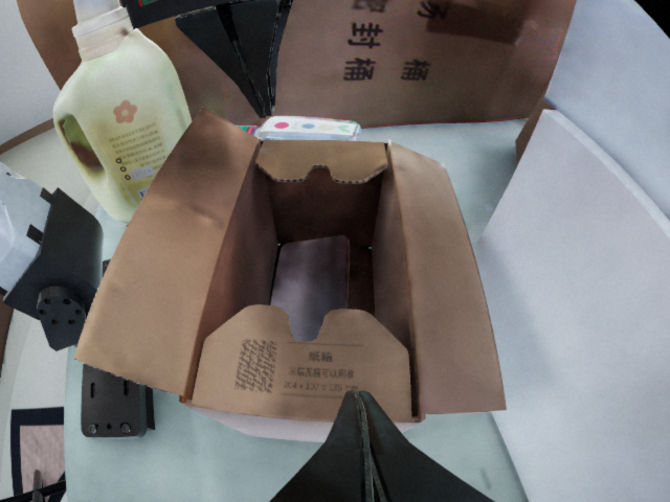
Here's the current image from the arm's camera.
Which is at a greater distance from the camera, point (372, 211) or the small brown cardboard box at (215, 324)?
I think point (372, 211).

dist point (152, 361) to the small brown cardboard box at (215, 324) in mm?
Around 47 mm, point to point.

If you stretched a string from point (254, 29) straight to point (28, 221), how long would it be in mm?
About 169 mm.

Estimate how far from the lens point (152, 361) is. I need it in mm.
That's 125 mm.

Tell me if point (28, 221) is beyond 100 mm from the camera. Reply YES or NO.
YES

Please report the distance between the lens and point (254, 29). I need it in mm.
Its depth is about 114 mm.

